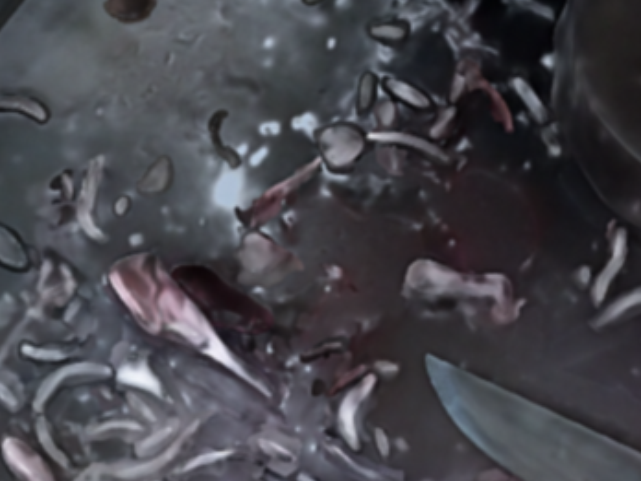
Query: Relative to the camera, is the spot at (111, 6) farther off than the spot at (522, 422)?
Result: yes
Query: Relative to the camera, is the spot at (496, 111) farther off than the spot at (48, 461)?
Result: yes
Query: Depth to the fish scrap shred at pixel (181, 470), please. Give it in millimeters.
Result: 717
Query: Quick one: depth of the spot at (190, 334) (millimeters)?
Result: 758
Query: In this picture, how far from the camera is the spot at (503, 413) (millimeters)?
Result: 749
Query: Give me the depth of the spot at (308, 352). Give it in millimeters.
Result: 767
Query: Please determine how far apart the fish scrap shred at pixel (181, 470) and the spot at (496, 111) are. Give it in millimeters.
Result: 348
